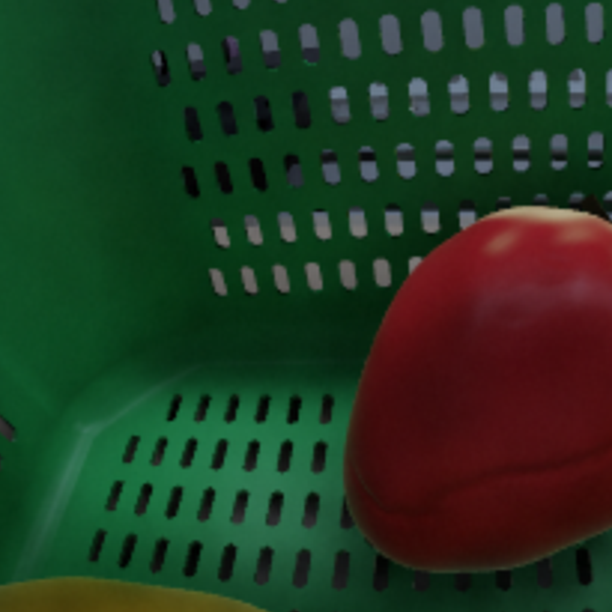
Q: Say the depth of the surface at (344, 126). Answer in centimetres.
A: Somewhere near 11.2 centimetres.
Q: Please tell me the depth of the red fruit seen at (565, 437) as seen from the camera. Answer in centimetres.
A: 6.7 centimetres or so.
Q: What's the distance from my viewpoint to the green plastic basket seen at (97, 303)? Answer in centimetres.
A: Roughly 13.3 centimetres.
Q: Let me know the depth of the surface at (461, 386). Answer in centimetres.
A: It's roughly 7.2 centimetres from the lens.
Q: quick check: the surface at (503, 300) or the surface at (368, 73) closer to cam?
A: The surface at (503, 300) is in front.
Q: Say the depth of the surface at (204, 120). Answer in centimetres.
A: Estimated at 11.6 centimetres.
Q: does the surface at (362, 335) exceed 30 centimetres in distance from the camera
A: nope
